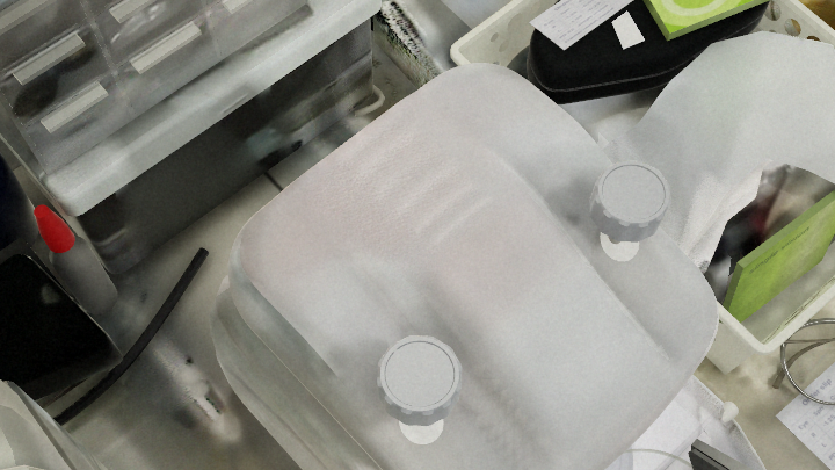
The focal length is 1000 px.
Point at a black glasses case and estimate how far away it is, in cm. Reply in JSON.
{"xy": [573, 82], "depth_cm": 59.4}
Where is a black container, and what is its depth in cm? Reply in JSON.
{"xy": [41, 360], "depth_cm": 55.7}
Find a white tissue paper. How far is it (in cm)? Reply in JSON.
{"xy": [799, 103], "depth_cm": 59.3}
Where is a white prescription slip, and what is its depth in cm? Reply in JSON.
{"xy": [804, 417], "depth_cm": 62.1}
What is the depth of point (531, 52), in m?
0.598
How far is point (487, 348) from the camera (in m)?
0.374
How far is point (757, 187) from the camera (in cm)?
59.5
